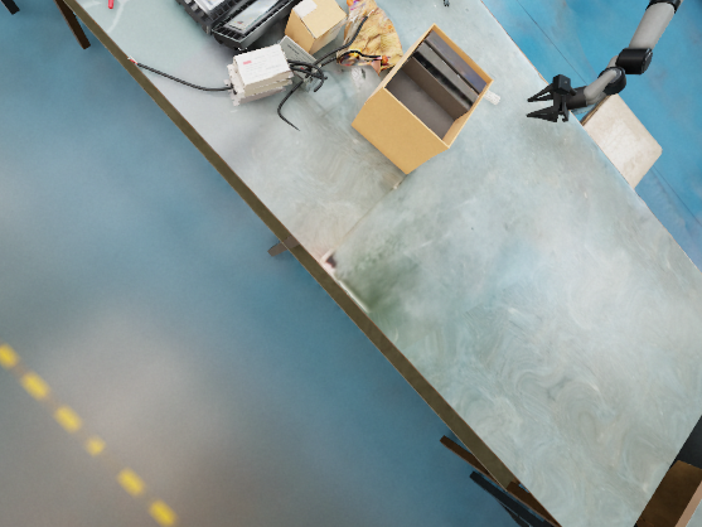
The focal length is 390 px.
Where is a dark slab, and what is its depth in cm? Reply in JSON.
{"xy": [478, 85], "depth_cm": 96.3}
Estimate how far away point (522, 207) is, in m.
1.202
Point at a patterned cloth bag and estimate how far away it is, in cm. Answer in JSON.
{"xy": [386, 39], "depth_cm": 113.8}
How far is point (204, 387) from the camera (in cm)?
172.1
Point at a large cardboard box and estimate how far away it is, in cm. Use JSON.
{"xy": [387, 115], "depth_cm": 95.8}
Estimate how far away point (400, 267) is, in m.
1.089
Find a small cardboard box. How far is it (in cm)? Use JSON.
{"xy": [319, 15], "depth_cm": 100.8}
